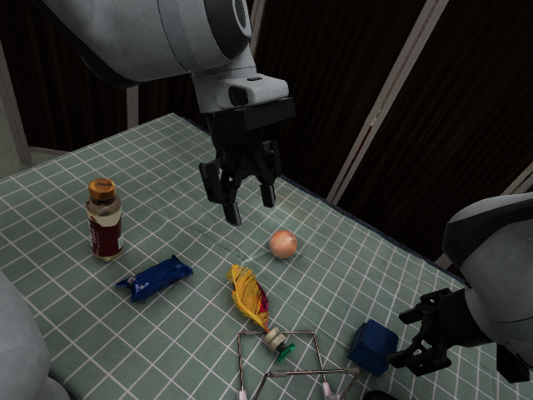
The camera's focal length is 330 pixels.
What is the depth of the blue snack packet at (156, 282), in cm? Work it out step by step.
Physical size: about 4.6 cm
Edges: (149, 268), (160, 290)
Size in pixels = sqrt((160 - 149)^2 + (290 - 268)^2) = 25 px
Depth = focal length * physical size / size in pixels = 330 * 4.6 / 25 = 60.7 cm
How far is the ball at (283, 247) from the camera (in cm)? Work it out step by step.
Physical size: about 6.2 cm
Edges: (283, 230), (283, 258)
Size in pixels = 258 - 230 = 28 px
Depth = focal length * physical size / size in pixels = 330 * 6.2 / 28 = 73.1 cm
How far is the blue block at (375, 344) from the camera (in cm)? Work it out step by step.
Physical size: about 8.4 cm
Edges: (361, 366), (386, 327)
Size in pixels = sqrt((386 - 361)^2 + (366 - 327)^2) = 46 px
Depth = focal length * physical size / size in pixels = 330 * 8.4 / 46 = 60.3 cm
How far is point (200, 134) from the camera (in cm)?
103.8
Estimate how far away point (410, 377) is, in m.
0.620
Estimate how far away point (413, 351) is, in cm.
49.3
